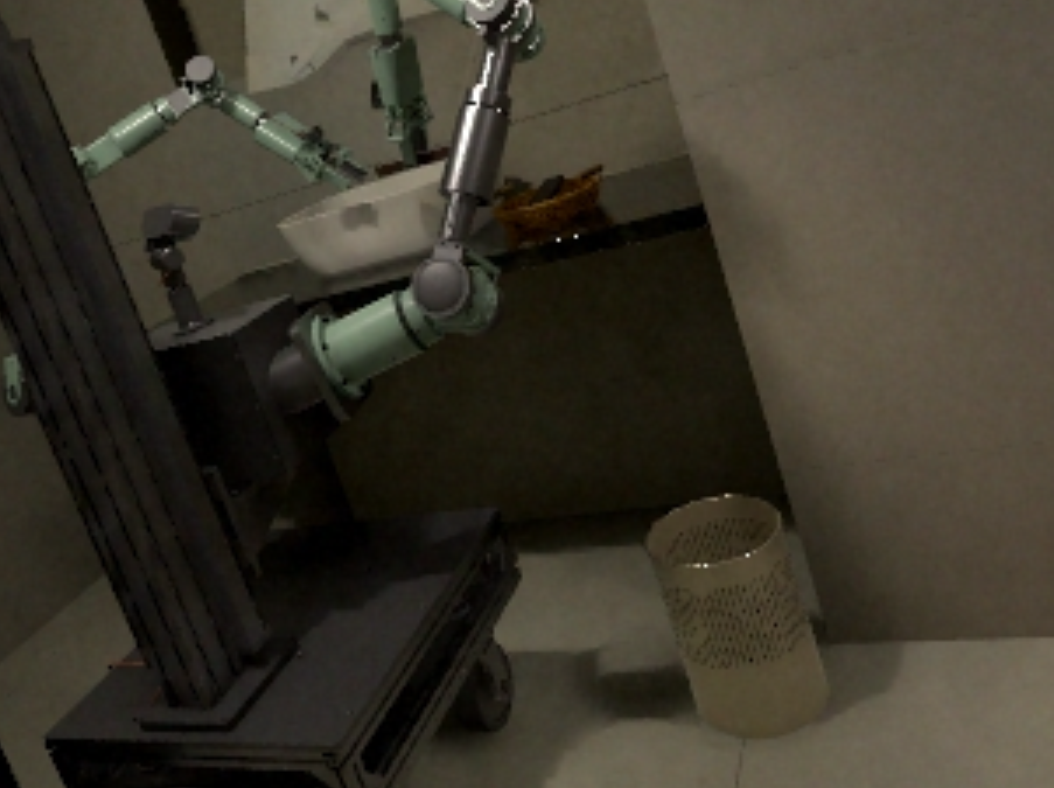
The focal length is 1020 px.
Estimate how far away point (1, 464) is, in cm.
284.7
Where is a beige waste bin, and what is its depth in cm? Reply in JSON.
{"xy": [751, 663], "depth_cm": 149.5}
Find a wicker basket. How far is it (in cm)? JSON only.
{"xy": [548, 211], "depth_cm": 178.1}
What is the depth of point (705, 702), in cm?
157.0
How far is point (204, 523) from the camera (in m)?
1.395
